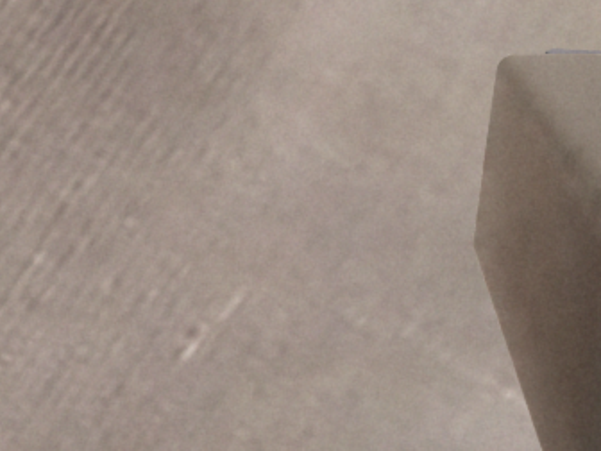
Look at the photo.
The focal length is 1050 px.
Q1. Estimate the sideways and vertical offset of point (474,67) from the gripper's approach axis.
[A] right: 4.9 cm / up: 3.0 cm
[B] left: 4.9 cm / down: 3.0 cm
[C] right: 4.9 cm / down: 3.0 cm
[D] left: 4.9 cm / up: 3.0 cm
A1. [C]

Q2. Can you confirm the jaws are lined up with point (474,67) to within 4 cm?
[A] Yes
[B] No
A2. [B]

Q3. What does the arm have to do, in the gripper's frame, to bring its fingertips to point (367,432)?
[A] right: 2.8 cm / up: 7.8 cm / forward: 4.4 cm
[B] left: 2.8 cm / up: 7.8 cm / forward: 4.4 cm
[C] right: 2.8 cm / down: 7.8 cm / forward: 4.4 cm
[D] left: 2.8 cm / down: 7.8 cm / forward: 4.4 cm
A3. [C]

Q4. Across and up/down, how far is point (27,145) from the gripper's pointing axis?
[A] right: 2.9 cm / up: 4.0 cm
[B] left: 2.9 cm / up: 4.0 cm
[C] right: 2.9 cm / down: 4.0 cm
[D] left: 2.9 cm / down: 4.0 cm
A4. [D]

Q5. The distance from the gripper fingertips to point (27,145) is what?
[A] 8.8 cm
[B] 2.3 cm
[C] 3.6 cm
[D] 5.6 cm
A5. [A]

